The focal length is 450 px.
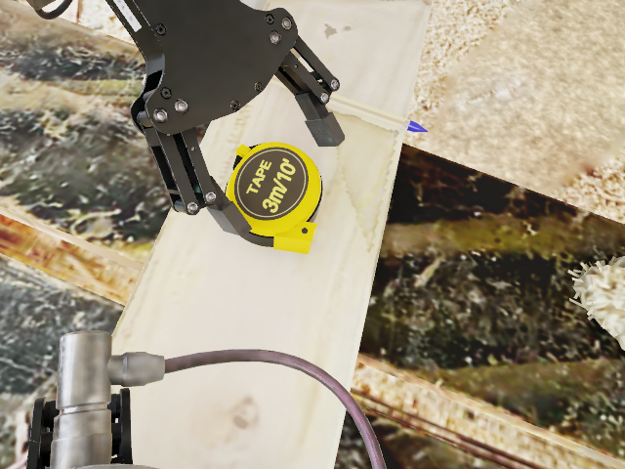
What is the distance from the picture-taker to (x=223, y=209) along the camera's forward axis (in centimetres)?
21.6

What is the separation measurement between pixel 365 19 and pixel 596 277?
257 mm

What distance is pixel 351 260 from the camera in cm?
26.5

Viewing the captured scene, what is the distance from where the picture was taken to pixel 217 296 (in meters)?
0.25

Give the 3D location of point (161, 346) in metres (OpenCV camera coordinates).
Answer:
(-0.079, 0.059, 0.234)

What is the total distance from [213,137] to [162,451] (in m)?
0.19

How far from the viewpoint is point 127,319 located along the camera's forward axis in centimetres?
23.9

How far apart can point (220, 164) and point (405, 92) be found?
14.6 centimetres

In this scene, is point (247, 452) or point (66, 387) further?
point (247, 452)

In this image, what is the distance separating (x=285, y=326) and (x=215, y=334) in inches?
1.49

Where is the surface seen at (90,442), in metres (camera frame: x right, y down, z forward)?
(-0.039, 0.036, 0.078)

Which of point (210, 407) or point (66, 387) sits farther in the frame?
point (210, 407)

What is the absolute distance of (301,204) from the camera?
252 mm

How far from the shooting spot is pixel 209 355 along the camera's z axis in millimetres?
100

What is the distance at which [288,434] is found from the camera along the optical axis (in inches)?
8.72

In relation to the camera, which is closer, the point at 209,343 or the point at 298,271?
the point at 209,343

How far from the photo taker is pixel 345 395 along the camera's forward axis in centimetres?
11.0
